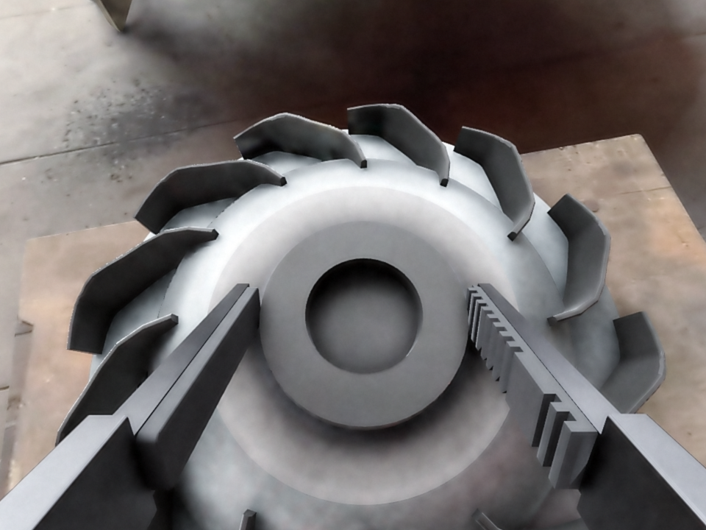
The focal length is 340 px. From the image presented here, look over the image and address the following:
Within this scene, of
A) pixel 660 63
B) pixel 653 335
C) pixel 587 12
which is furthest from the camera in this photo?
pixel 587 12

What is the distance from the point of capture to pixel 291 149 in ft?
0.541

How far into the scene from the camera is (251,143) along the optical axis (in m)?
0.161

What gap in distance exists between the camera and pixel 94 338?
0.430ft

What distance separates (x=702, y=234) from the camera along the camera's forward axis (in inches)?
10.24

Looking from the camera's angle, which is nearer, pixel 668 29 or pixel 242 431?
pixel 242 431

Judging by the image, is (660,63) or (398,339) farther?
(660,63)

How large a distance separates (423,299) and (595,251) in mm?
76

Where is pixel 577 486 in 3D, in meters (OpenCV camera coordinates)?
(0.036, 0.035, 0.053)

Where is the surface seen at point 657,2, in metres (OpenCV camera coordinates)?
(0.312, -0.268, 0.350)

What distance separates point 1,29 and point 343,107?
0.362 metres

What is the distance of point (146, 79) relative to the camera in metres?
0.329

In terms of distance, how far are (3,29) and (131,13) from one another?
0.416 feet

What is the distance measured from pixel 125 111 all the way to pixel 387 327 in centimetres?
34.0

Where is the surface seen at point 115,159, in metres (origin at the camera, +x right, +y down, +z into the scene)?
(-0.202, -0.089, 0.298)

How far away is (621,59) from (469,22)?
0.147m

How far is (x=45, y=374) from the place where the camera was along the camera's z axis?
0.155m

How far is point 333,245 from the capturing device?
0.350ft

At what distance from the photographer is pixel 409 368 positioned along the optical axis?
0.304 feet

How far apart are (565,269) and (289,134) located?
133 mm

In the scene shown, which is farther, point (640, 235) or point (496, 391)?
point (640, 235)

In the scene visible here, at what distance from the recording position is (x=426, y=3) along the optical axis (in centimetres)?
35.7

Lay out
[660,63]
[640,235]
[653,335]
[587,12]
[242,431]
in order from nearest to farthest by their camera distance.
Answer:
[242,431] < [653,335] < [640,235] < [660,63] < [587,12]
